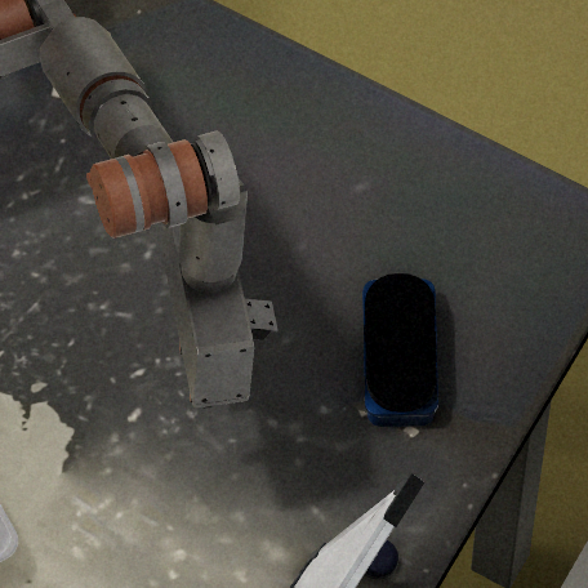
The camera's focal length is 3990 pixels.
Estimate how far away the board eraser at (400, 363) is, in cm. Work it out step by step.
Physical size ≈ 12.6 cm
Edges: (399, 273), (401, 426)
Size in pixels = √((401 − 399)² + (426 − 273)²) = 153 px
Depth = focal length × physical size ÷ size in pixels = 3990 × 12.6 ÷ 153 = 328.6 cm
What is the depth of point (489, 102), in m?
4.267
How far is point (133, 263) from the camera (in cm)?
334.9
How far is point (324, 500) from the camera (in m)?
3.267
